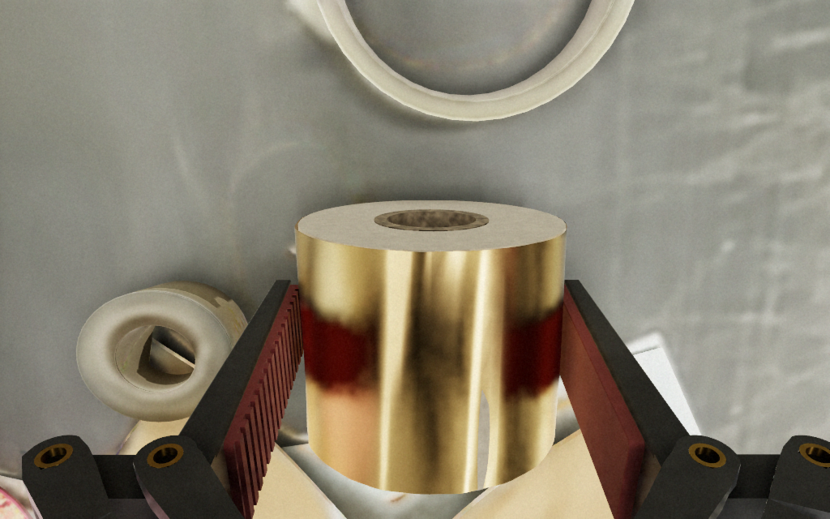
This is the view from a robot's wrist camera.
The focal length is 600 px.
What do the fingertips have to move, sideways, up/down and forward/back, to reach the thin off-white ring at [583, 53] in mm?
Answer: 43 mm right, 74 mm up and 6 mm forward
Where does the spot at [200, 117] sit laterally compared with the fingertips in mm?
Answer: 74 mm left
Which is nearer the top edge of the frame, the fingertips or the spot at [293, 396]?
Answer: the fingertips
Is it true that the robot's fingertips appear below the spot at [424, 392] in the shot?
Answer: no
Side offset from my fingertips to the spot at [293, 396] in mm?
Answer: 48 mm left
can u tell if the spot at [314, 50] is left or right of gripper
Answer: left
